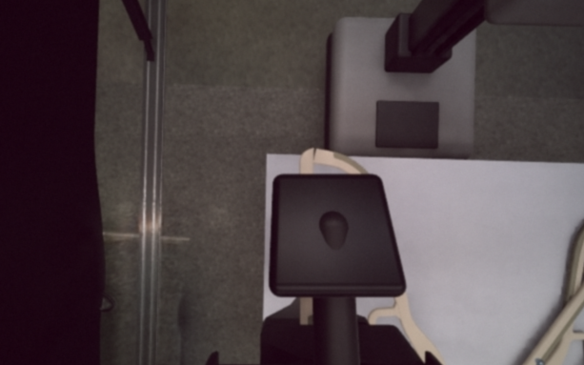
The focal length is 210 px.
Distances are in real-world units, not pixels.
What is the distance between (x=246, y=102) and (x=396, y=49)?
1.843 feet

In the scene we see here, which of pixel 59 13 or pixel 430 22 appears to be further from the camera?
pixel 59 13

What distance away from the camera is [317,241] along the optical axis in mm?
65

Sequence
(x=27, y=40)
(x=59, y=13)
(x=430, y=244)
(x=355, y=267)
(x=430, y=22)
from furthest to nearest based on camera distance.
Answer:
(x=59, y=13) → (x=27, y=40) → (x=430, y=22) → (x=430, y=244) → (x=355, y=267)

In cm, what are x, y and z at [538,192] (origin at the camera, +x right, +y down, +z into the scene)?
(26.5, 1.0, 22.7)

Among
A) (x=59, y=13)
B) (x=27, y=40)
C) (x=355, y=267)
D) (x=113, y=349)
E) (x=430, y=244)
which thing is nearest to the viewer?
(x=355, y=267)

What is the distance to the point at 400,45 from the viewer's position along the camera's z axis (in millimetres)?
587

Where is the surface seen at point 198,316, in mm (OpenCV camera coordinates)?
(-393, 563, 852)

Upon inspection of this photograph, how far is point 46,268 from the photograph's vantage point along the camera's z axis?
0.65m

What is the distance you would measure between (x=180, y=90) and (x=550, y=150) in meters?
1.58

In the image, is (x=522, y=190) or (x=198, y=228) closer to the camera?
(x=522, y=190)

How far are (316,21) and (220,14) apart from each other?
0.41m

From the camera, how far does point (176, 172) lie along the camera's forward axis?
0.85 meters

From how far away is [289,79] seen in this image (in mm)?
868

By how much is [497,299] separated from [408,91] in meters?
0.63

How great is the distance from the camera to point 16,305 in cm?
57.8

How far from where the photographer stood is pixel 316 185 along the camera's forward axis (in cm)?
7.4

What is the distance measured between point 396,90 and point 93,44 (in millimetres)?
1195

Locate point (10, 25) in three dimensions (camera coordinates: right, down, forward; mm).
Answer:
(-851, -474, 608)

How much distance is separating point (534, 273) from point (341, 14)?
1035 millimetres

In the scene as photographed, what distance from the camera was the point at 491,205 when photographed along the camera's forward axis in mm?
226

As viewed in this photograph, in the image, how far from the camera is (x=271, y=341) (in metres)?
0.10
